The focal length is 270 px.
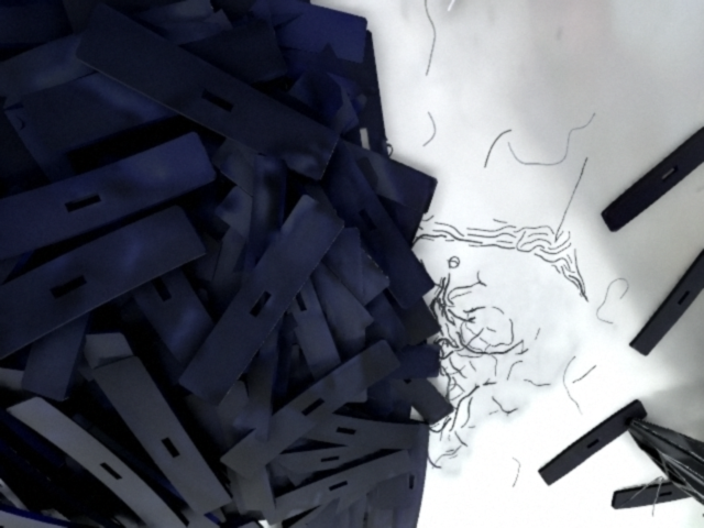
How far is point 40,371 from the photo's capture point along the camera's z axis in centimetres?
10.3

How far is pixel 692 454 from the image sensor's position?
181 millimetres

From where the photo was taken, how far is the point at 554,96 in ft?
0.506

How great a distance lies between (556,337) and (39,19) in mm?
318

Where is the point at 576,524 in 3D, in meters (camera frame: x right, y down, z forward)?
(0.188, 0.217, 0.226)

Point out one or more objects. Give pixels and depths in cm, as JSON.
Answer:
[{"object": "black strip", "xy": [666, 320], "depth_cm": 19.1}, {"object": "dark grey strip", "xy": [201, 376], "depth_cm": 11.5}]

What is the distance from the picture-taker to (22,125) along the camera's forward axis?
0.105 m

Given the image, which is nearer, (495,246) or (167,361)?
(167,361)

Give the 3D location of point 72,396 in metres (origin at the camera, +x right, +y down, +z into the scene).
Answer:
(-0.125, 0.059, 0.121)

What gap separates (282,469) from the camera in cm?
15.8

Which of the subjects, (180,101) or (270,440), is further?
(270,440)

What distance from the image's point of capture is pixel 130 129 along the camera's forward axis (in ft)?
0.349

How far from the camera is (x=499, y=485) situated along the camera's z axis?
208mm

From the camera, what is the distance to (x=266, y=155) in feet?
0.369

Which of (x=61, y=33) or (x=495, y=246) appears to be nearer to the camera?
(x=61, y=33)

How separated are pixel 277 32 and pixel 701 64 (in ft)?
0.801

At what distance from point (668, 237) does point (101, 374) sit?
32.5cm

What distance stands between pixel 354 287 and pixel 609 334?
0.194 metres
